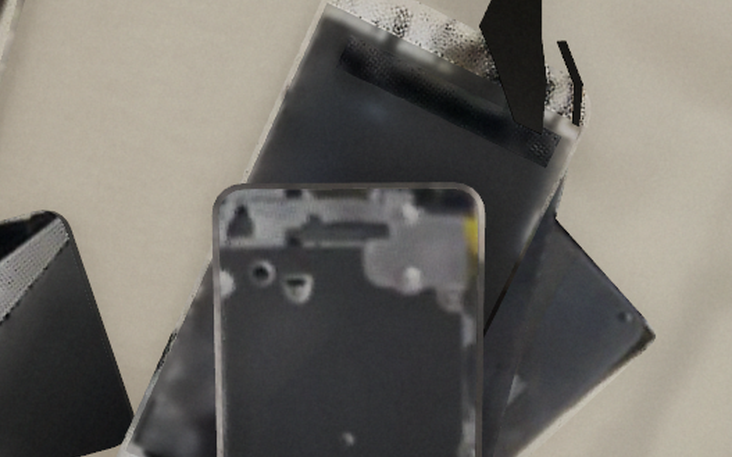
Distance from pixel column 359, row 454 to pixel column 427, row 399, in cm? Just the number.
2.3
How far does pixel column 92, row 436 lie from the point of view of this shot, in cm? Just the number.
13.0
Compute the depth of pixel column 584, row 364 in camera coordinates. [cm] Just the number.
13.6
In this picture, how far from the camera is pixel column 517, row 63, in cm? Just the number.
12.4
